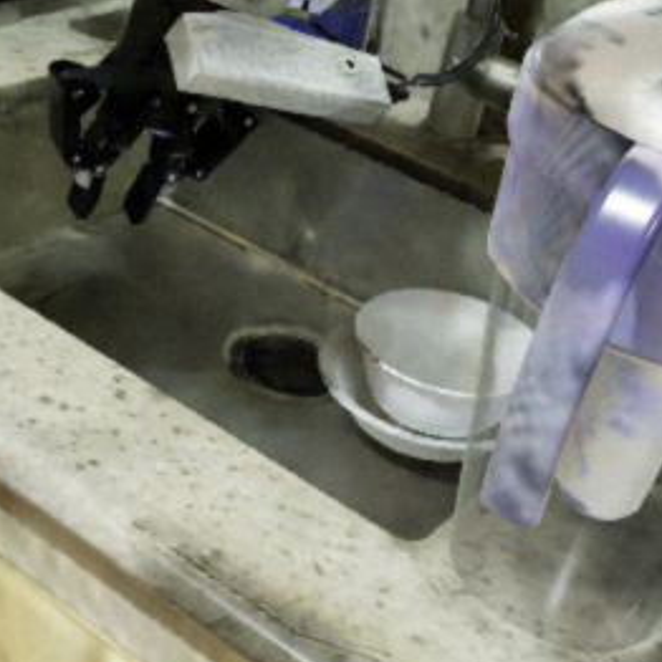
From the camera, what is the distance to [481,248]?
36.73 inches

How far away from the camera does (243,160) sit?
1.053 meters

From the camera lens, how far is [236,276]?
41.04 inches

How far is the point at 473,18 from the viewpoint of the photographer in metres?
0.939

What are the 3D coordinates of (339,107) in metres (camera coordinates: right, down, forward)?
(0.005, -0.124, 0.648)

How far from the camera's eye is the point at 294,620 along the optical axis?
49.9 centimetres

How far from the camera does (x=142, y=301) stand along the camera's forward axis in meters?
0.980

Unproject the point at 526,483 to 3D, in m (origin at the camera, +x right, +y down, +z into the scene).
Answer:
(0.064, 0.050, 0.381)

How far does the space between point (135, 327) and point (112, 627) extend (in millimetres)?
378

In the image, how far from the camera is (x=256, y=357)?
980 mm

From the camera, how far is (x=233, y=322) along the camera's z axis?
98.0 centimetres
